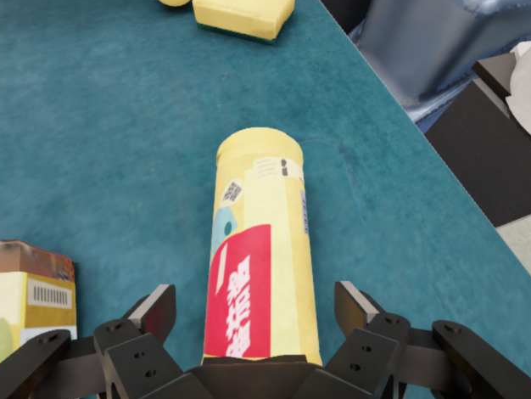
Ignoring sideways offset, the yellow sponge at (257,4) is ahead of the fingertips along the gripper's pointing direction by 14.1 centimeters.
The fingertips would draw even with the surface at (418,193) after a forward move of 6.3 centimeters.
The remaining forward travel before the fingers are even with the surface at (125,114) is 10.5 centimeters.
Relative to the jaws, the side-to-side position of the surface at (135,105) is 11.3 centimeters to the left.
The camera is separated from the surface at (135,105) by 24.1 centimeters.
In the left-right direction, the surface at (125,114) is displaced from the claw by 12.1 centimeters to the left.
The TCP must translate sideways to align with the surface at (418,193), by 13.1 centimeters to the right.
